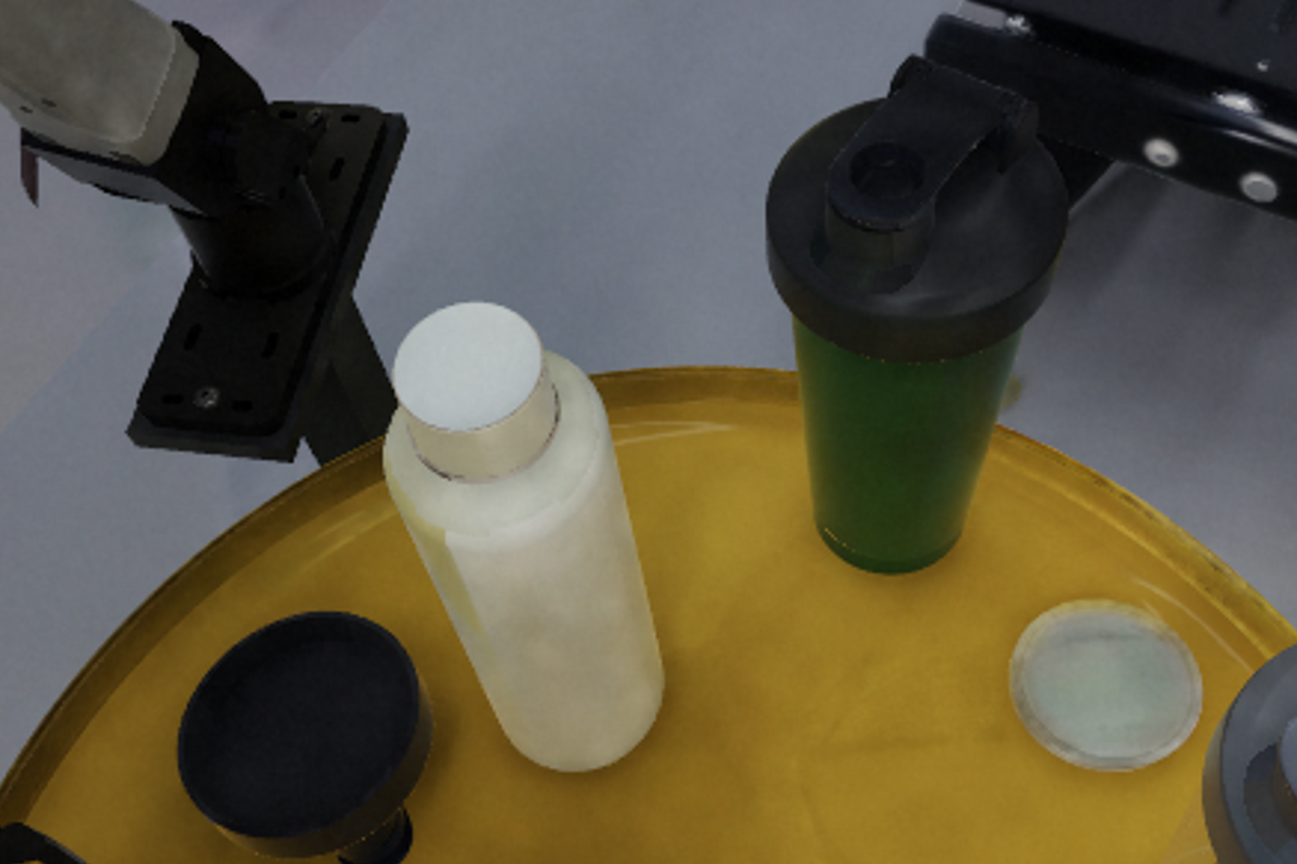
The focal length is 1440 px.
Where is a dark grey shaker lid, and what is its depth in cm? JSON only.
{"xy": [933, 236], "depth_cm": 43.1}
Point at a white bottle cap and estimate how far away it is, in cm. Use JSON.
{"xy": [482, 405], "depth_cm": 38.9}
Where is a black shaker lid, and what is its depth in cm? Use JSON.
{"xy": [339, 773], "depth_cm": 54.7}
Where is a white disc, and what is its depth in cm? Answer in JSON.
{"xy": [1132, 681], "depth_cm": 56.3}
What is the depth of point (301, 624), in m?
0.571
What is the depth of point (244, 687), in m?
0.571
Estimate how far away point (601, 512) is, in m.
0.432
